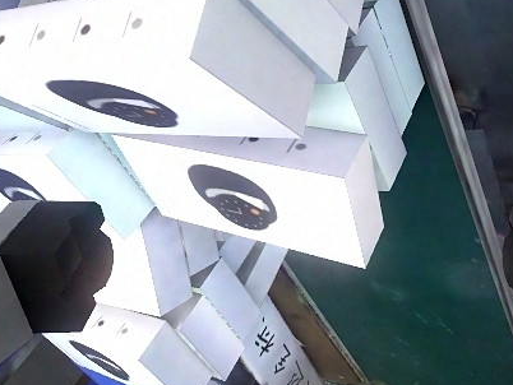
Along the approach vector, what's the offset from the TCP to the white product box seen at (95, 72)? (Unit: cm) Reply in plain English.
Along where the gripper points, the separation between its tips and the white product box seen at (95, 72) is 11.8 cm.
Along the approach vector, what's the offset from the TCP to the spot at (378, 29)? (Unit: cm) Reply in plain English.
Along where the gripper points, the separation between its tips and the spot at (378, 29) is 22.3 cm.
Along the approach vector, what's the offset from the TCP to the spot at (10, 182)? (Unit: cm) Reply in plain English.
Along where the gripper points, the separation between its tips and the spot at (10, 182) is 22.2 cm.
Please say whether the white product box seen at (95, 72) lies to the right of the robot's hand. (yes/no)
No
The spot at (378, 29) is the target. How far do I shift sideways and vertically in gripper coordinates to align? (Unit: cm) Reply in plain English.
To line the gripper up with the spot at (378, 29) in its own frame, it should move 3.4 cm to the right and 2.6 cm down.
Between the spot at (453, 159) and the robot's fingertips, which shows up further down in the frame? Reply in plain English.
In the frame, the robot's fingertips appear further down.
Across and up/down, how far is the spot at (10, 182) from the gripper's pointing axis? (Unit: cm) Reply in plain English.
The alignment correction needed for the spot at (10, 182) in the gripper frame is 21.9 cm to the left and 13.4 cm down.
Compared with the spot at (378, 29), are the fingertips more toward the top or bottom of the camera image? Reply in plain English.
The fingertips are nearer the bottom of the camera image than the spot at (378, 29).
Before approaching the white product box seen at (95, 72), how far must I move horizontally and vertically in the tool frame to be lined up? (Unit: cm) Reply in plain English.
The alignment correction needed for the white product box seen at (95, 72) in the gripper frame is 9.1 cm to the left and 1.3 cm down.
